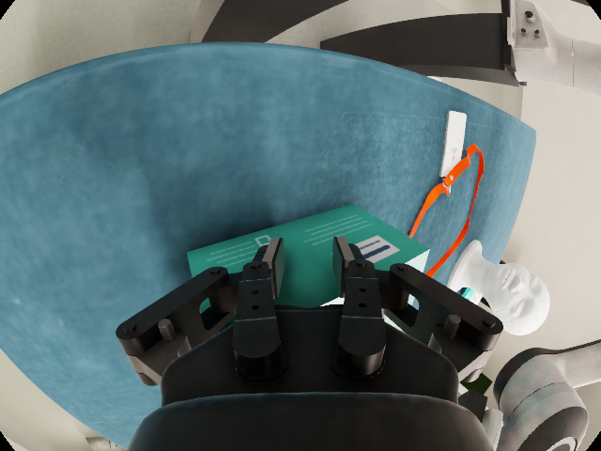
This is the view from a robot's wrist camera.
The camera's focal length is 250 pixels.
**From where this photo was taken, how far away is the orange lanyard at 432,194 (cm)?**
approx. 30.6 centimetres

**Which is more close to camera, the id card at 454,132 or the spot at pixel 124,306?**
the spot at pixel 124,306

**How far away from the viewer does the spot at pixel 491,75 sit (cm)?**
approx. 39.1 centimetres

**What distance separates the spot at pixel 142,94 from the camera (cm)?**
approx. 12.0 centimetres

**In this picture, how far from the camera is the spot at pixel 29,176 (cm)?**
approx. 9.5 centimetres

**which is deeper the spot at pixel 288,353 or the spot at pixel 164,23**
the spot at pixel 164,23

**Depth to the spot at pixel 497,282, please. (Unit: cm)**
approx. 38.6 centimetres

